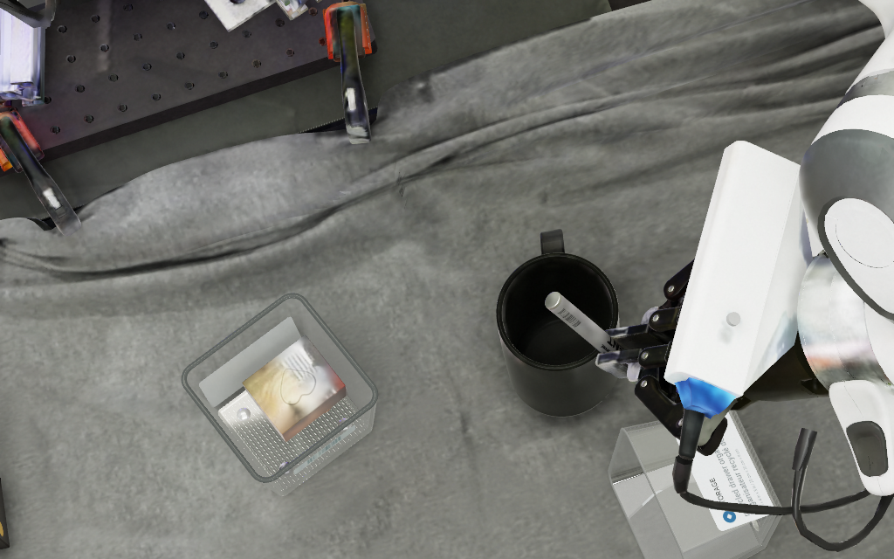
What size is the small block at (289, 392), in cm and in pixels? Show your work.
Physical size ≈ 5.6 cm
Opposite edges: (263, 413), (328, 363)
Size in pixels = √((328 − 263)² + (413 − 363)²) = 82 px
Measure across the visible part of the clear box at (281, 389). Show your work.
Physical size ≈ 11.2 cm
Opposite edges: (236, 330), (335, 458)
Size in pixels = √((335 − 236)² + (458 − 330)²) = 162 px
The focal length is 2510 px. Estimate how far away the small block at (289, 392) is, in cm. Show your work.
Distance = focal length × physical size ÷ size in pixels = 2510 × 5.6 ÷ 82 = 171.4 cm
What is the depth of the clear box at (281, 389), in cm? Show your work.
Distance = focal length × physical size ÷ size in pixels = 2510 × 11.2 ÷ 162 = 173.5 cm
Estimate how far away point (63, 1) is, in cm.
180.3
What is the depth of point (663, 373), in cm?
141.0
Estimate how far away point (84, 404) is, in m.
1.762
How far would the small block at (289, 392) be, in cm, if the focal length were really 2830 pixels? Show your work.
Distance = focal length × physical size ÷ size in pixels = 2830 × 5.6 ÷ 82 = 193.3 cm
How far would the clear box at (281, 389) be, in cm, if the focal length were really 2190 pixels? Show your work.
Distance = focal length × physical size ÷ size in pixels = 2190 × 11.2 ÷ 162 = 151.4 cm
